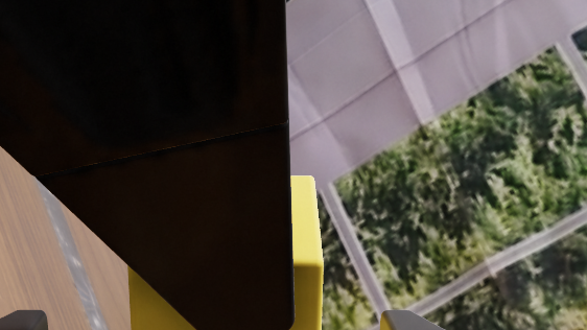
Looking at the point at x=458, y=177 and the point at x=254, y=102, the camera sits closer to the point at x=254, y=102.
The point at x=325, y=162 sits 91.4 cm from the camera.
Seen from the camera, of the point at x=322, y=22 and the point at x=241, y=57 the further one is the point at x=322, y=22.
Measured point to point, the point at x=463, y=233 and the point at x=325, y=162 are 12.5 cm apart.
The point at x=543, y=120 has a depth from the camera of 84.7 cm.
